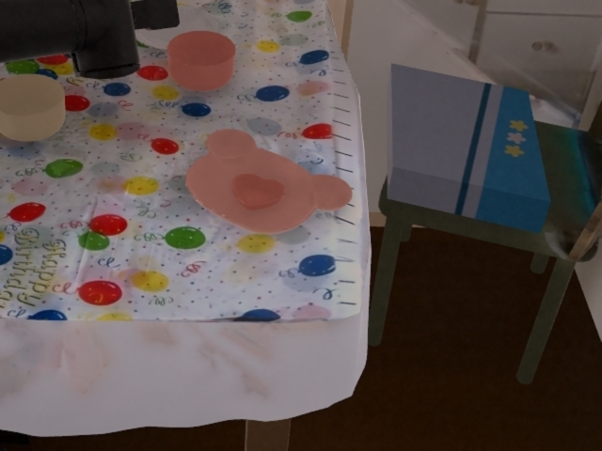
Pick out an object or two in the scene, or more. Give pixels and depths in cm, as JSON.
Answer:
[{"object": "cream bowl", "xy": [29, 116], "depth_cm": 132.4}, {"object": "heart-shaped dish", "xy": [256, 197], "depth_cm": 130.2}, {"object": "pink plate", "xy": [207, 187], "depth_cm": 130.9}, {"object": "pink bowl", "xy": [215, 58], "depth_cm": 155.0}]

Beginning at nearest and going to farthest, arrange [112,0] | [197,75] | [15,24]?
[15,24]
[112,0]
[197,75]

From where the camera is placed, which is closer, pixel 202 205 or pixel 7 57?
pixel 7 57

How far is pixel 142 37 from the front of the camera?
157.9cm

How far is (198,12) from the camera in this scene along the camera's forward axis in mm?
1648

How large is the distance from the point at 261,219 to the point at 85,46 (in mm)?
324

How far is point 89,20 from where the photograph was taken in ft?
3.682

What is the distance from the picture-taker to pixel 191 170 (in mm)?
1300

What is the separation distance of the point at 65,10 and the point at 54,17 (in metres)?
0.018

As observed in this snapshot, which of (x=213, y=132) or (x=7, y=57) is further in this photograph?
(x=213, y=132)

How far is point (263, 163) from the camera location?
1342 mm

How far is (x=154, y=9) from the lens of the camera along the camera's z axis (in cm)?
132.6

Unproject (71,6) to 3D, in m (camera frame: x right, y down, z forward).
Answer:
(-0.272, -0.260, 1.111)

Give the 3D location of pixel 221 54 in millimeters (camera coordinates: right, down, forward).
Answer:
(-131, -280, 1542)

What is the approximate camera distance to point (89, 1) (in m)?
1.126

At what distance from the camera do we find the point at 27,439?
70.83 inches

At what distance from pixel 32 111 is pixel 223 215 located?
1.281 ft

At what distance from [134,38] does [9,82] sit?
0.314m
